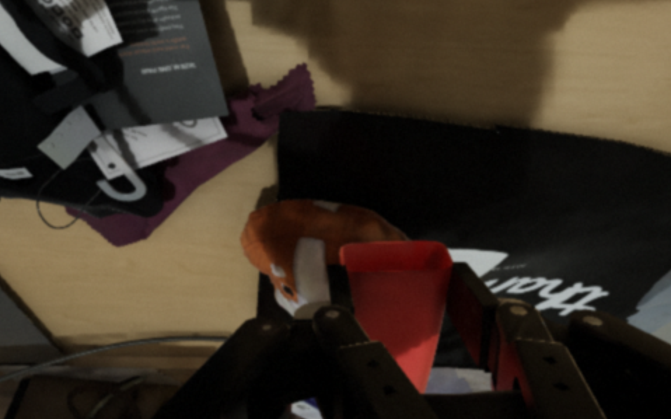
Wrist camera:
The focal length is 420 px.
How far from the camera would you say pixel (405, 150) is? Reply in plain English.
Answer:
Looking through the camera, pixel (405, 150) is about 234 mm away.
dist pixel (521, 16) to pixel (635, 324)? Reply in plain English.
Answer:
Measured in 3D, the distance from pixel (521, 16) to pixel (635, 324) is 335 mm.
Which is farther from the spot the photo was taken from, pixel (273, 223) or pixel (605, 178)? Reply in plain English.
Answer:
Of pixel (273, 223) and pixel (605, 178), the one farther from the camera is pixel (605, 178).
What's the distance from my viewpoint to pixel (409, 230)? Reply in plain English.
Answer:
Pixel (409, 230) appears at a camera distance of 256 mm.
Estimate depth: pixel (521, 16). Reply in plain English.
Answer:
Pixel (521, 16) appears at a camera distance of 192 mm.
